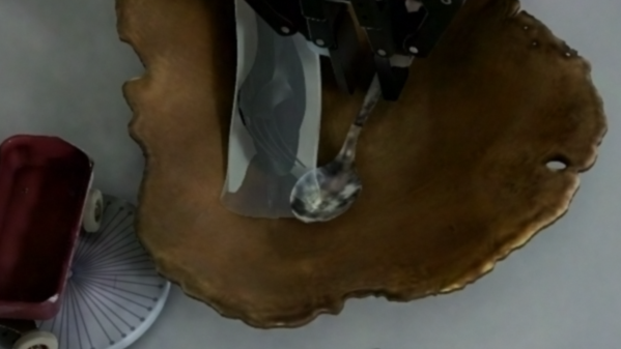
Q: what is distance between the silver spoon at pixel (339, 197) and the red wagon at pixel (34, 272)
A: 157 millimetres
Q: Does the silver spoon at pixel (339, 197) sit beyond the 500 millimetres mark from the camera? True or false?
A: true
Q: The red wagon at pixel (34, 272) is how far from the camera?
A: 1102 millimetres
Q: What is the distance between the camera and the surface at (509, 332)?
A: 1095 millimetres
